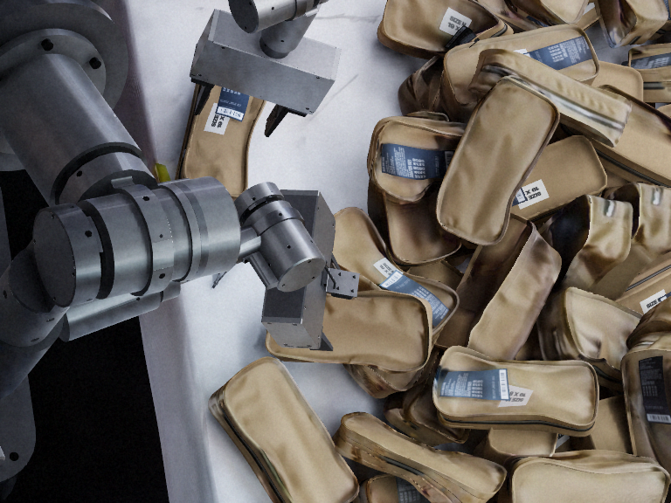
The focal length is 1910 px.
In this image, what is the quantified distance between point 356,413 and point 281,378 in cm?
9.9

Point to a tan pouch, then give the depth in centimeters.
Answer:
(517, 125), 218.8 centimeters

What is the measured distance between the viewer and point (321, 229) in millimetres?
2016

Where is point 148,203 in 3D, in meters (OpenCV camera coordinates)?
(-0.136, -0.035, 1.389)

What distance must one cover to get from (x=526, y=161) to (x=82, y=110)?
84.6 cm

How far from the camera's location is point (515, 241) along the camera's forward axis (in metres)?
2.226

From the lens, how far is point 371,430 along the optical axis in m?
2.146

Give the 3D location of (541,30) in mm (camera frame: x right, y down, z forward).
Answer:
(254, -273, 2352)

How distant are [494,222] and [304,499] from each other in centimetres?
39.2

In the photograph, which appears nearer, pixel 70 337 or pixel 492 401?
pixel 70 337

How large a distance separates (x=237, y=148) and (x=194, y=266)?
2.831ft

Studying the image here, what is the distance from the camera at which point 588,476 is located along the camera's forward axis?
84.40 inches

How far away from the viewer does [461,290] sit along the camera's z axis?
2.252 meters

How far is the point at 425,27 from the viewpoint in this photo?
2.403m

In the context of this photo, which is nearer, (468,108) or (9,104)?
(9,104)

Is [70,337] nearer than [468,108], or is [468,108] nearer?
[70,337]

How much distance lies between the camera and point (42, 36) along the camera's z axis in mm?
1485

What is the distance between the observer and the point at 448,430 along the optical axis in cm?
219.0
